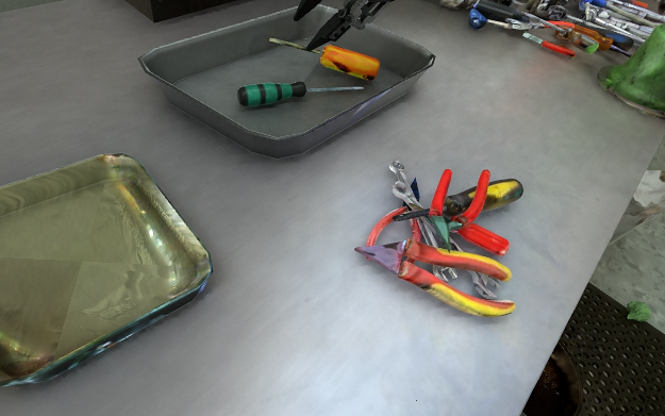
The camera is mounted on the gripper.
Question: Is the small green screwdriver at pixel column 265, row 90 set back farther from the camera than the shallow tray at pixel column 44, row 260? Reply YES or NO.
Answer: YES

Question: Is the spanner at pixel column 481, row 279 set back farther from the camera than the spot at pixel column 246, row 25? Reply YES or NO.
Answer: NO

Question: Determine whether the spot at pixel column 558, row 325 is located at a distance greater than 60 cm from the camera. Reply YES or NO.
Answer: NO

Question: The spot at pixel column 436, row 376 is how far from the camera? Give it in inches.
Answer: approximately 13.7 in

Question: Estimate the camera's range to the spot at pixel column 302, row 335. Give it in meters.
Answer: approximately 0.349 m

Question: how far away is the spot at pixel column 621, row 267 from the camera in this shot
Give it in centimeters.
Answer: approximately 167.4 cm

